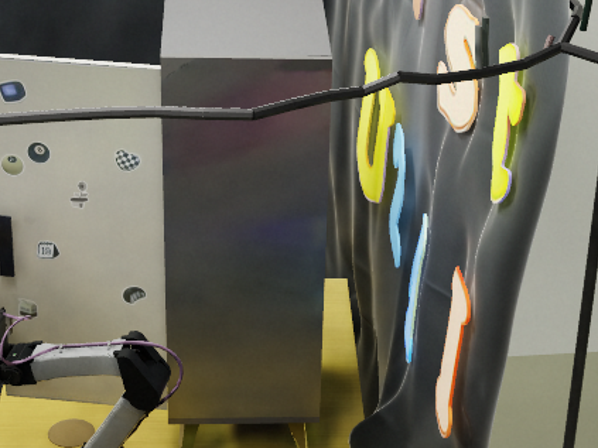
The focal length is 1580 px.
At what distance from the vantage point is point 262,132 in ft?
9.815

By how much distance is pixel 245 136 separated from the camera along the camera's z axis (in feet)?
9.824

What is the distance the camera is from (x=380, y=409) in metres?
3.239

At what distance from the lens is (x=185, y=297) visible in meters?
3.160

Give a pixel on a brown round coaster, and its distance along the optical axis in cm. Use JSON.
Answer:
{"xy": [62, 437], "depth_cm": 345.3}

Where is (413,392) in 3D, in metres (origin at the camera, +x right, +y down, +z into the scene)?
(0.225, 0.331, 3.110)

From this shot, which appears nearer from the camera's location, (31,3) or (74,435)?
(74,435)

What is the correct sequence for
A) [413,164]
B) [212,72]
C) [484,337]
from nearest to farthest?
1. [484,337]
2. [212,72]
3. [413,164]

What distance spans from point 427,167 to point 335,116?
92.8 centimetres

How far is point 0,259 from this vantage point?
3155 millimetres

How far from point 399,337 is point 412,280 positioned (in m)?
0.162

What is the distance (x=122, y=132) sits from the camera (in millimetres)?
3023

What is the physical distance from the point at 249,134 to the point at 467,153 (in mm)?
447

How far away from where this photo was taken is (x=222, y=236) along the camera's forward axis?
10.161ft

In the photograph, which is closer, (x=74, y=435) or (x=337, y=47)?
(x=74, y=435)

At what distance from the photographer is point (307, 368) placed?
3255 millimetres

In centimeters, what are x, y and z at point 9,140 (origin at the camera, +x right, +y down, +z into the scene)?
(-55.6, -16.0, 306.4)

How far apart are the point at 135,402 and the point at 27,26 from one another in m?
1.485
